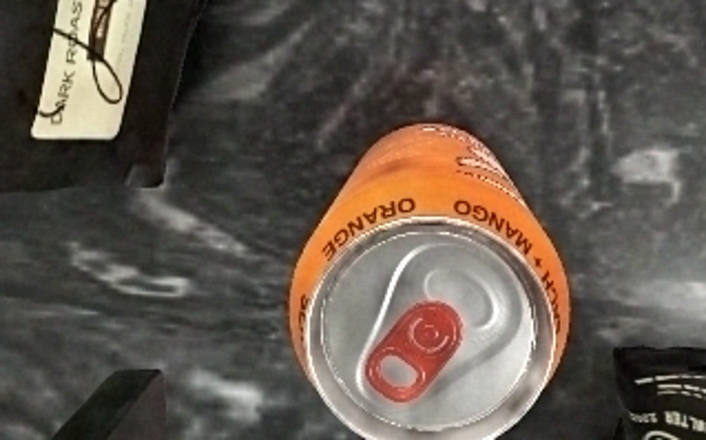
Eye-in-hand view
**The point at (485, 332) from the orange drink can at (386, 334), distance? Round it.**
I'd say 2 centimeters.

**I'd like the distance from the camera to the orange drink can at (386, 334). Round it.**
I'd say 17 centimeters.

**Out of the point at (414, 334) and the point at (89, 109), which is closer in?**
It looks like the point at (414, 334) is nearer.

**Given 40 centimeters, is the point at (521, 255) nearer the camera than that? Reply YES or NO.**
YES

